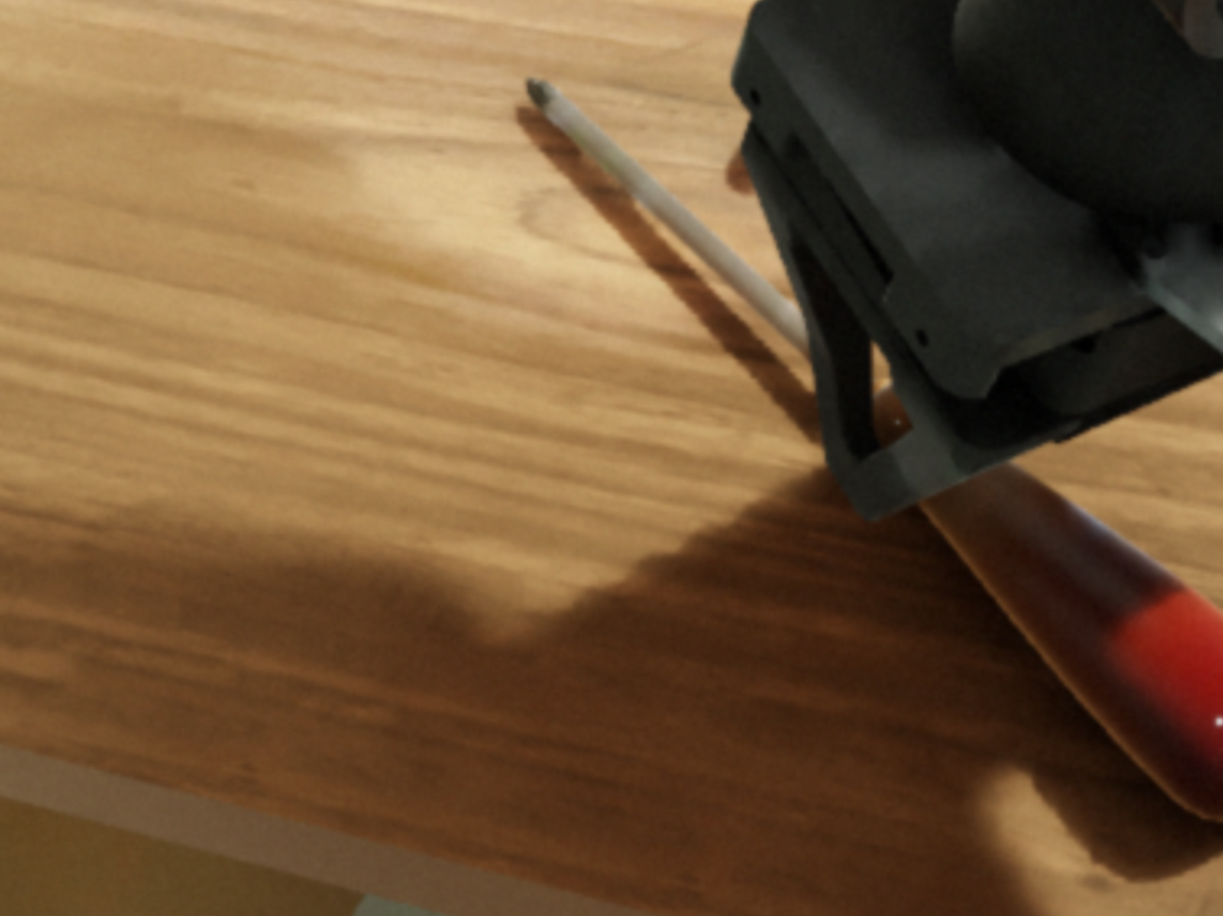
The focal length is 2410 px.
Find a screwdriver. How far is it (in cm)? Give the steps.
Position in the image: (1091, 580)
Edge pixels: (1064, 684), (1174, 574)
Apparent size = √((1174 - 1064)² + (684 - 574)²) = 156 px
Real size ≈ 2.6 cm
Depth = focal length · real size / apparent size = 2410 · 2.6 / 156 = 40.2 cm
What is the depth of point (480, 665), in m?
0.434
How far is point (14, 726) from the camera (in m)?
0.435
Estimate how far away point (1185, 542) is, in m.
0.437
